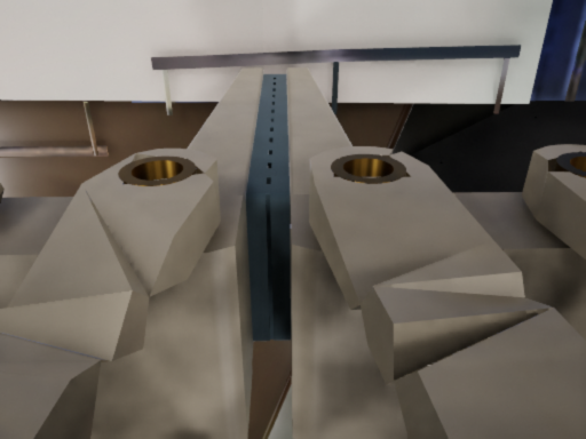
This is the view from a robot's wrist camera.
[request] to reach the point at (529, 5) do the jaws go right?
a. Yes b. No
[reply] a. Yes
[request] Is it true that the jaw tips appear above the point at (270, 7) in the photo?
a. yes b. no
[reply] b. no
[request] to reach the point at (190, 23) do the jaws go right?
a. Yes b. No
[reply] b. No
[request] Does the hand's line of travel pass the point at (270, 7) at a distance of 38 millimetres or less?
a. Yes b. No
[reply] a. Yes
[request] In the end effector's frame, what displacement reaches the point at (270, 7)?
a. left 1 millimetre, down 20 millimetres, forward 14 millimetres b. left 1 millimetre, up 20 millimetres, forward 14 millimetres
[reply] b. left 1 millimetre, up 20 millimetres, forward 14 millimetres
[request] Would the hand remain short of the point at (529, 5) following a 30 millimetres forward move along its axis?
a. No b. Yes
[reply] a. No
